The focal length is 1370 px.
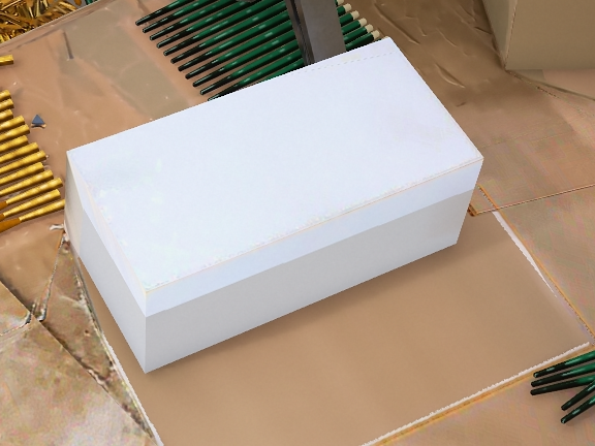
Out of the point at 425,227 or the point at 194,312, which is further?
the point at 425,227

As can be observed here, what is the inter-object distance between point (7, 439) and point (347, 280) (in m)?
0.220

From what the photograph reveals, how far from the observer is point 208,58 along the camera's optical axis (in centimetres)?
93.4

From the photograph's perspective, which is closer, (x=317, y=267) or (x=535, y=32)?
(x=317, y=267)

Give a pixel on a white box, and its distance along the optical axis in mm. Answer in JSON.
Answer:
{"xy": [336, 178], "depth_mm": 774}

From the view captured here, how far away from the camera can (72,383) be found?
0.770 metres

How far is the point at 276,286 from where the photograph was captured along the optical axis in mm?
783

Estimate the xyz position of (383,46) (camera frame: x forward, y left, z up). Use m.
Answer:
(0.840, -0.053, 0.108)

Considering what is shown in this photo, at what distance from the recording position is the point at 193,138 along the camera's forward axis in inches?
30.79

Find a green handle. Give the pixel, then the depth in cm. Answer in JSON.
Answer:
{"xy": [259, 19], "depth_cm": 95.6}

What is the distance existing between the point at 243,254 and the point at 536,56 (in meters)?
0.317

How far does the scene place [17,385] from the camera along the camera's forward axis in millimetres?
766

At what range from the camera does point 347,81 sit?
0.820m

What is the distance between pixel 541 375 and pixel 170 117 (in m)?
0.264

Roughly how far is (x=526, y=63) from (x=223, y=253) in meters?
0.322

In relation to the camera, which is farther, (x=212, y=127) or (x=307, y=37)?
(x=307, y=37)

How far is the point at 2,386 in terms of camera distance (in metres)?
0.765

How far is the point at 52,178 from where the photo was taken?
857 mm

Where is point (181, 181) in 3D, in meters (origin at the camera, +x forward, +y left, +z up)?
(0.763, 0.065, 0.023)
